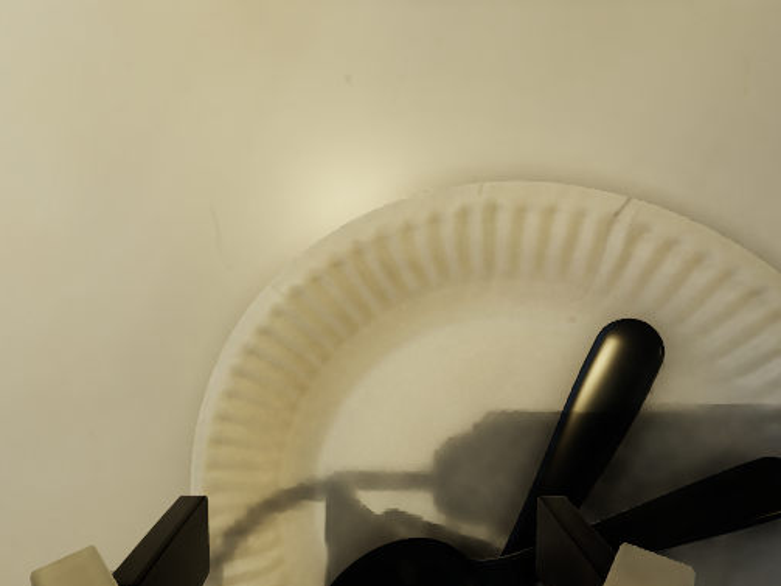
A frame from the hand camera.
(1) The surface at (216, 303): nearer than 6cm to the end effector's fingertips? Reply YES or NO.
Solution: NO
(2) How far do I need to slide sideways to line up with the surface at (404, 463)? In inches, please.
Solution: The side offset from the fingertips to the surface at (404, 463) works out to 0.5in right.
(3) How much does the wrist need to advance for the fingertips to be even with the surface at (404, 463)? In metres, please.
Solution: Along where the gripper points, the separation between its tips and the surface at (404, 463) is 0.036m.
